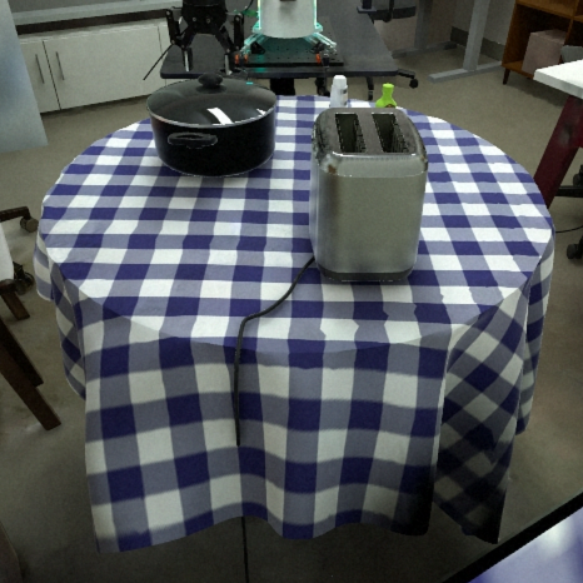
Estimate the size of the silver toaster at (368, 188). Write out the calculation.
Real span ≈ 26.5 cm
Edge pixels: (365, 281), (371, 107)
Apparent span = √((371 − 365)² + (281 − 107)²) = 174 px
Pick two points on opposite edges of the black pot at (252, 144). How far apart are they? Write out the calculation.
Real span ≈ 22.9 cm
Edge pixels: (155, 146), (275, 141)
Apparent span = √((275 − 155)² + (146 − 141)²) = 120 px
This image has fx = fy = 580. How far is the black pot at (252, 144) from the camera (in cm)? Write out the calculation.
Distance = focal length × real span / apparent span = 580 × 22.9 / 120 = 110.7 cm
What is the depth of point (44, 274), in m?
1.061
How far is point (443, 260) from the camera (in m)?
0.902
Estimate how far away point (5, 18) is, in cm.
251.4
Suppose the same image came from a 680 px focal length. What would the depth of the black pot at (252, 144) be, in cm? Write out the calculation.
Distance = focal length × real span / apparent span = 680 × 22.9 / 120 = 129.8 cm
